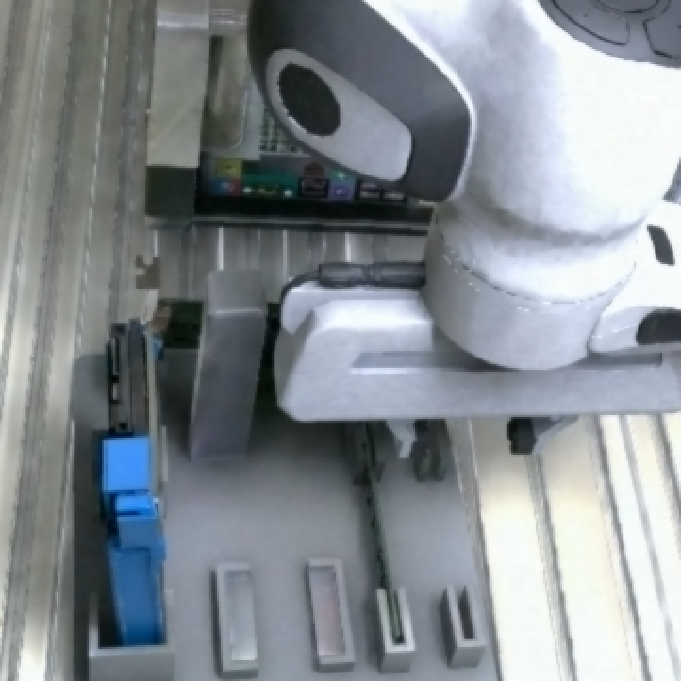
Which sits closer to the camera, the ram module located at <370, 497> or the surface at <42, 82>, in this frame? the ram module located at <370, 497>
Depth reading at the surface at <289, 461>? around 834 millimetres
How far is the surface at <619, 285> away from the ram module located at <370, 497>? around 249 millimetres
Q: distance between the surface at <291, 408> and the surface at <289, 461>? around 159 millimetres
